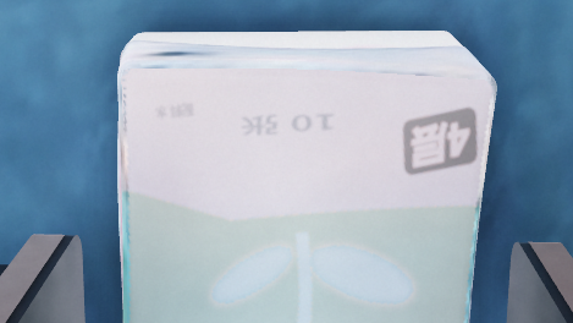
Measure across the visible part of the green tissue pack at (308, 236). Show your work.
Physical size: about 5.2 cm
Opposite edges: (122, 236), (477, 236)
Size in pixels = 477 - 122 = 355 px
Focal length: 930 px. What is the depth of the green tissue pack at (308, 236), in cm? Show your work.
Distance from the camera = focal length * physical size / size in pixels = 930 * 5.2 / 355 = 13.6 cm
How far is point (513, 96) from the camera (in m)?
0.169
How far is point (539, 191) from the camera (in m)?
0.173
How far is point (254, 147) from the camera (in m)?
0.132
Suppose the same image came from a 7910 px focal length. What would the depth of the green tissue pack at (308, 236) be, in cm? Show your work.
Distance from the camera = focal length * physical size / size in pixels = 7910 * 5.2 / 355 = 115.9 cm
